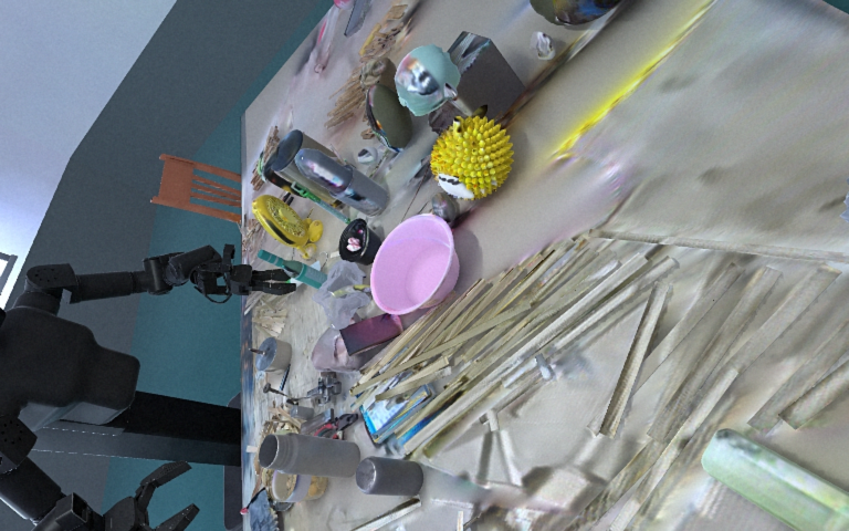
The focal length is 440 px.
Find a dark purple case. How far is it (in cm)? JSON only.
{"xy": [368, 328], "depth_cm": 106.0}
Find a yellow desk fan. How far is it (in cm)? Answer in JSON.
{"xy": [279, 228], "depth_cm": 133.8}
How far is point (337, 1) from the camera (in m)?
2.016
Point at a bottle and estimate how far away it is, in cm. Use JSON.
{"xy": [308, 166], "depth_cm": 112.5}
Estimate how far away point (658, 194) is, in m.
0.785
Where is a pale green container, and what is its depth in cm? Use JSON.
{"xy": [803, 511], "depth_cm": 48.0}
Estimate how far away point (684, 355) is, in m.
0.662
